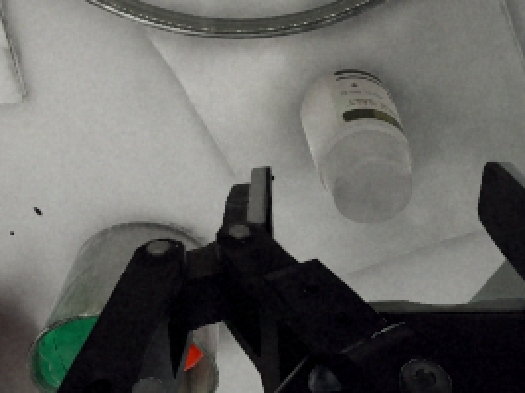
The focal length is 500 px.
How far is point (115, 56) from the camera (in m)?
0.230
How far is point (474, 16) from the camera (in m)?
0.212
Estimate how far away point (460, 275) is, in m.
0.301
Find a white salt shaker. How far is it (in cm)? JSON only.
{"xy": [358, 97], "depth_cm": 20.0}
